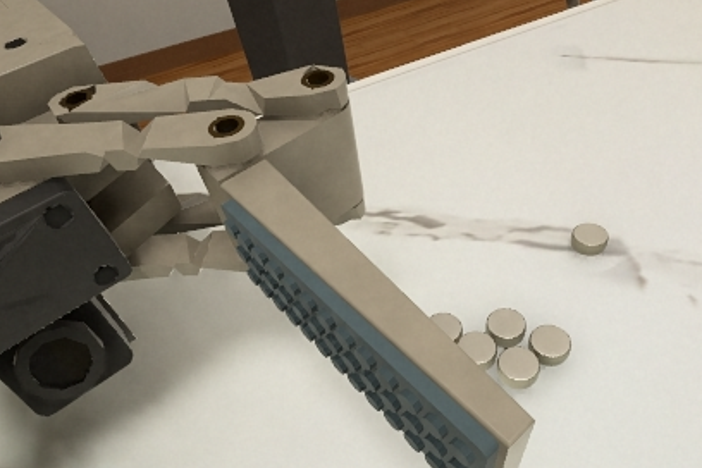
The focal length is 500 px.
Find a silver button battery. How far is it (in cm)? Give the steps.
Pixel: (517, 372)
Opposite edges: (518, 345), (518, 388)
Size in pixels = 388 − 345 = 43 px
Physical size ≈ 1.2 cm
Distance from the camera = focal length × physical size ÷ size in pixels = 500 × 1.2 ÷ 43 = 14.0 cm
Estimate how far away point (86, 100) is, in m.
0.09
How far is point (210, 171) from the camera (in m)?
0.08
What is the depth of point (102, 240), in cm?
9.0
